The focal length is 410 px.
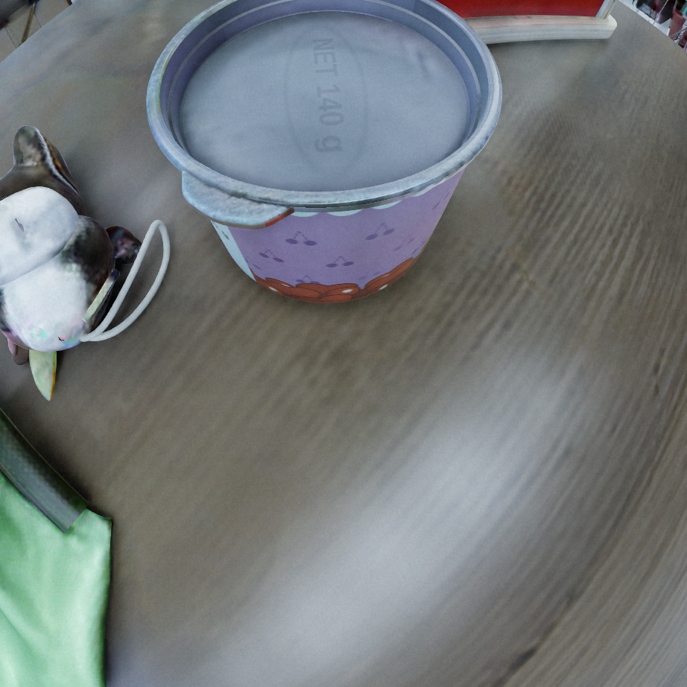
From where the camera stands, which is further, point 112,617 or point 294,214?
point 112,617

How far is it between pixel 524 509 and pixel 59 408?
134 mm

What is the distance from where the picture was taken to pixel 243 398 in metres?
0.103

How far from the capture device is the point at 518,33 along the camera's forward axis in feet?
0.419

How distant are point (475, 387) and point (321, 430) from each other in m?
0.042

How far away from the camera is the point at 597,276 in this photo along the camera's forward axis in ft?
0.372

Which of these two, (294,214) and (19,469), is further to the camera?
(19,469)

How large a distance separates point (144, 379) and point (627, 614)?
16.7 centimetres

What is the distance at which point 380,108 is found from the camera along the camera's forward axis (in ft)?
0.224

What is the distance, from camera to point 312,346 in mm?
106

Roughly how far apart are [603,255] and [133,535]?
0.164 metres

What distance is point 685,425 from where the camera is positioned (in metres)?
0.105

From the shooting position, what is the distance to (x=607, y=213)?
118 mm

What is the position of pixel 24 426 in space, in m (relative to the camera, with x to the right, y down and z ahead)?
(-0.096, 0.028, 0.098)

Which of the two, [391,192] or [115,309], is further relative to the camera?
[115,309]

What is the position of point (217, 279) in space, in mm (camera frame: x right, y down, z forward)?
(-35, -17, 109)

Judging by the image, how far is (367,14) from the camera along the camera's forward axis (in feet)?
0.246
